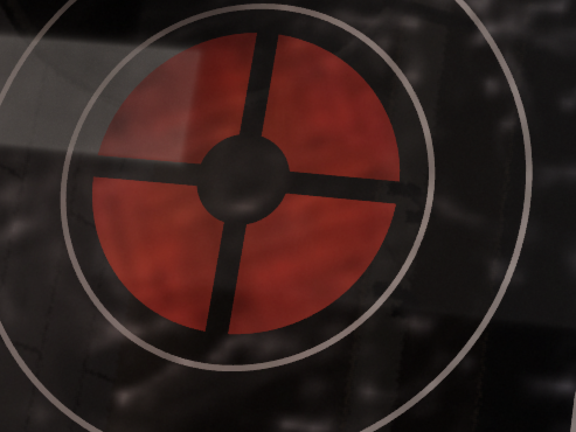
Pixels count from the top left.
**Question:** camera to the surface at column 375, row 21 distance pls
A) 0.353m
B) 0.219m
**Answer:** B)

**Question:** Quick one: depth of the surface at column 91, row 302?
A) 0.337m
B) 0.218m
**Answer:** B)

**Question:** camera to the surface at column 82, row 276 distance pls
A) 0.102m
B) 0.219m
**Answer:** B)

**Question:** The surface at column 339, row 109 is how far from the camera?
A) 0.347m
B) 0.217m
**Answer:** B)

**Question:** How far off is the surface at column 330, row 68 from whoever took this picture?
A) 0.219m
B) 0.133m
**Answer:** A)

